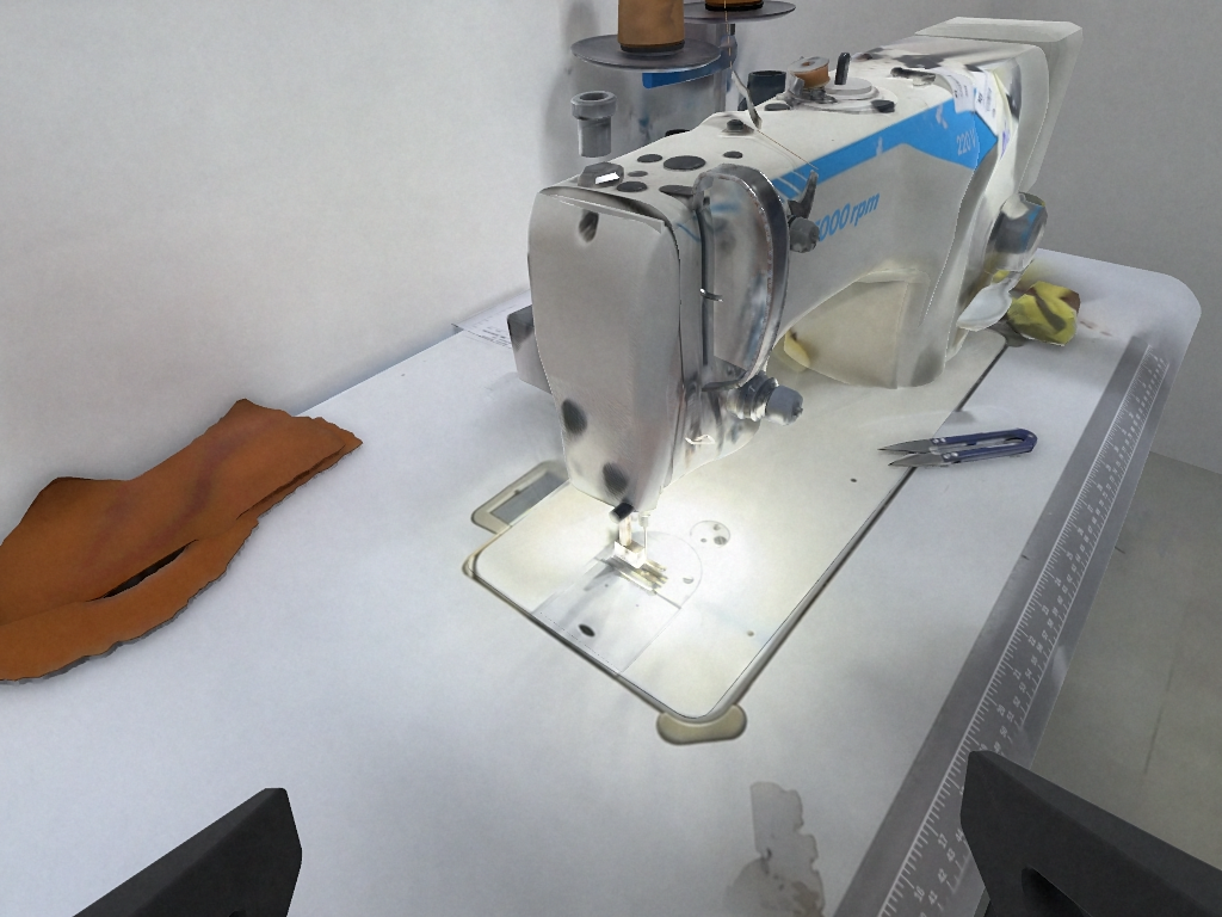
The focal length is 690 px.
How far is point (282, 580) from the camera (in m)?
0.406
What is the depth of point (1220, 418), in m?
1.456
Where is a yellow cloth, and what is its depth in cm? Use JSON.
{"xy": [1055, 325], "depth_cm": 57.1}
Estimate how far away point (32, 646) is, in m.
0.363
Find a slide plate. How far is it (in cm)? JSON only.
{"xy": [585, 611], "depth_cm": 37.7}
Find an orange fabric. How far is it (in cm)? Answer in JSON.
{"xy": [124, 528], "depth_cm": 42.2}
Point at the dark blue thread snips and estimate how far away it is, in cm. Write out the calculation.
Position in the image: (1013, 448)
Opposite edges: (903, 456), (1038, 439)
Span in the image = √((1038 − 903)² + (456 − 439)²) = 136 px
True span ≈ 9.3 cm
Depth = focal length × true span / span in the image = 690 × 9.3 / 136 = 47.2 cm
